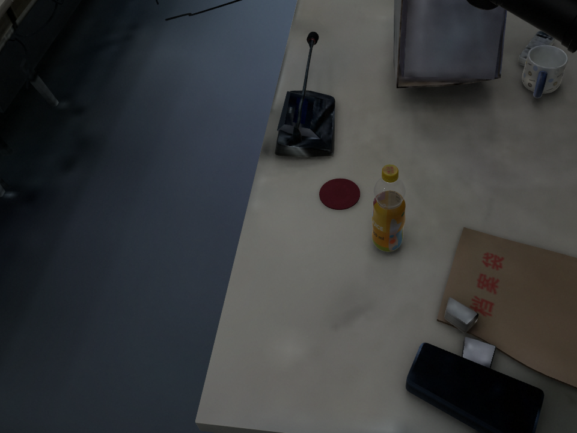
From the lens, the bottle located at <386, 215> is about 110.6 centimetres away.
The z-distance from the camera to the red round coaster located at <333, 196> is 130.5 centimetres.
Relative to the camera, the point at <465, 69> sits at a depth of 137.8 centimetres.
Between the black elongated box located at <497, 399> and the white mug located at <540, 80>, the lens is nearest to the black elongated box.
